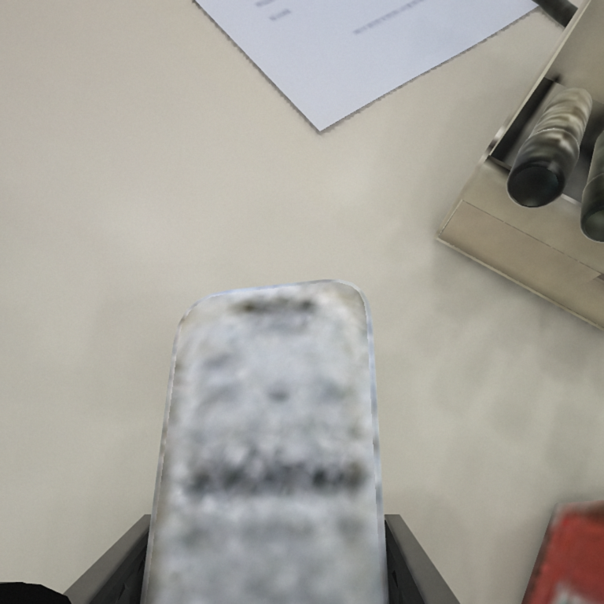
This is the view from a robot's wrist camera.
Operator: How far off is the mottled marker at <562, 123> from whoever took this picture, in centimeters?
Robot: 15.7 cm
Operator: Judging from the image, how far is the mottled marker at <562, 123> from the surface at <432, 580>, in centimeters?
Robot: 17.2 cm
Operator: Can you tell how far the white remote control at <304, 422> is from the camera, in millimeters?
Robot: 88 mm
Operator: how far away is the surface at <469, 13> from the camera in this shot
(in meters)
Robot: 0.296 m
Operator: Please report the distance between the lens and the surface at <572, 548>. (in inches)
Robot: 6.0 in
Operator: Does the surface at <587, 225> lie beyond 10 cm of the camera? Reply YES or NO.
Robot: YES
